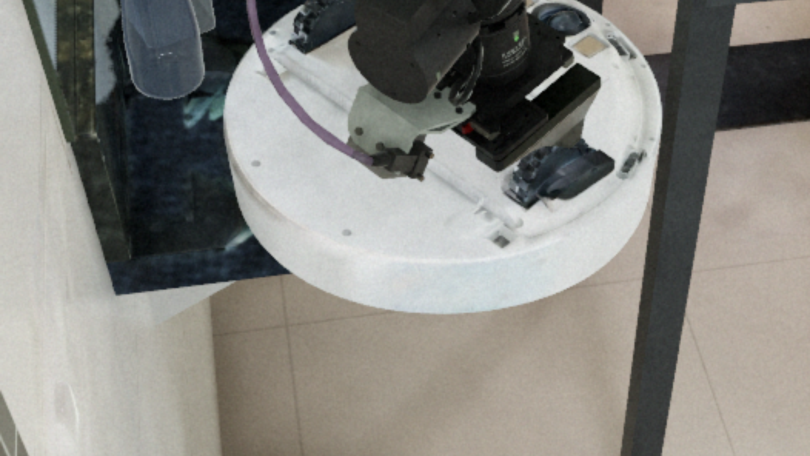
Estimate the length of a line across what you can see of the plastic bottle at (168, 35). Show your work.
True size ≈ 6.3 cm
Endpoints: (124, 41), (200, 31)
Size in pixels = √((200 - 124)² + (41 - 31)²) = 77 px
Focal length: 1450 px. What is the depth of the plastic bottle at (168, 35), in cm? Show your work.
Distance = focal length · true size / size in pixels = 1450 · 6.3 / 77 = 118.6 cm
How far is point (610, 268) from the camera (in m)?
2.29
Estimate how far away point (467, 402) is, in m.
2.10
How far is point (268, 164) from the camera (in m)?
1.13
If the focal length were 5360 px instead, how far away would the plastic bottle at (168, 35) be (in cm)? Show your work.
Distance = focal length · true size / size in pixels = 5360 · 6.3 / 77 = 438.5 cm
